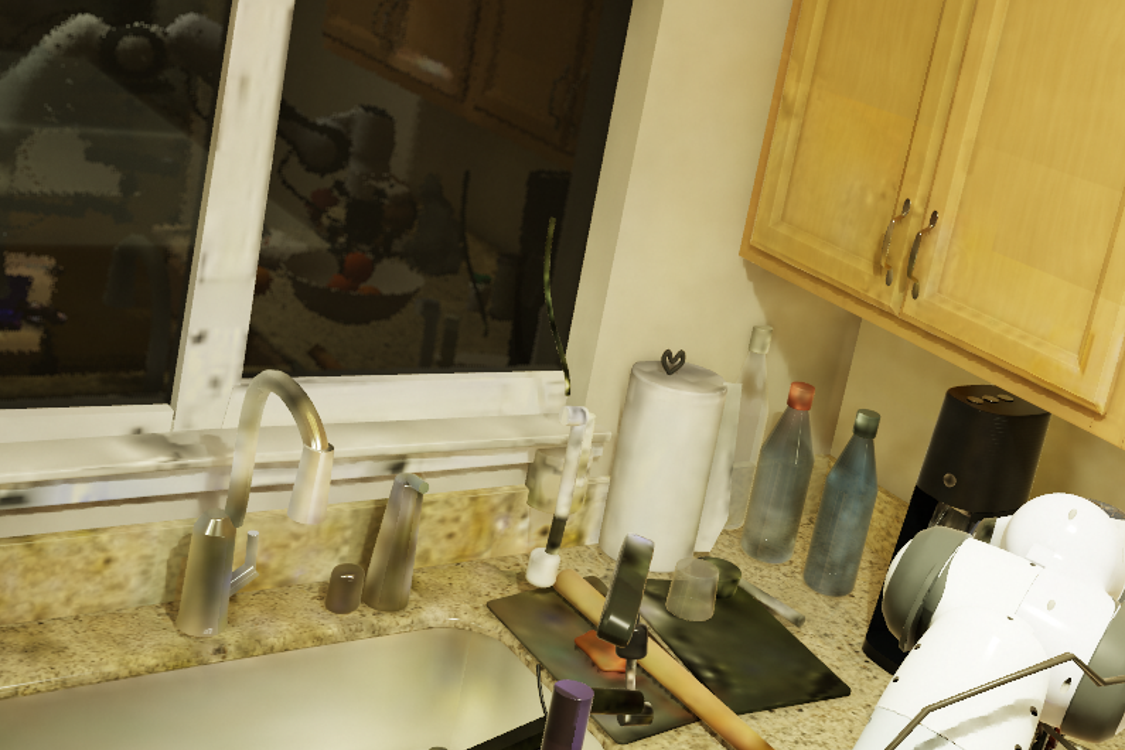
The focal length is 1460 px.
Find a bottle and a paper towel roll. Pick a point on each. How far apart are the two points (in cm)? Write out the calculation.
Bottle: at (776, 538), depth: about 234.7 cm
Paper towel roll: at (672, 442), depth: about 219.7 cm
Offset in the image plane: about 23.8 cm
Depth offset = 234.7 - 219.7 = 15.0 cm
Straight-line distance = sqrt(offset in the image plane^2 + depth offset^2) = sqrt(23.8^2 + 15.0^2) = 28.1 cm
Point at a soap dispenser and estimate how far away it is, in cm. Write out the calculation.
Location: (396, 561)
Edge pixels: (382, 611), (410, 472)
Apparent size = sqrt((410 - 382)^2 + (611 - 472)^2) = 142 px
Physical size: about 19.5 cm
Depth = focal length * physical size / apparent size = 1460 * 19.5 / 142 = 200.5 cm
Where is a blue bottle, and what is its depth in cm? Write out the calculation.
Location: (844, 539)
Edge pixels: (824, 595), (870, 409)
Apparent size = sqrt((870 - 824)^2 + (595 - 409)^2) = 192 px
Physical size: about 30.3 cm
Depth = focal length * physical size / apparent size = 1460 * 30.3 / 192 = 230.4 cm
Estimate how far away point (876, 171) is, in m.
2.077
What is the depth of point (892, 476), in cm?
249.0
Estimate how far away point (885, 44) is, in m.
2.066
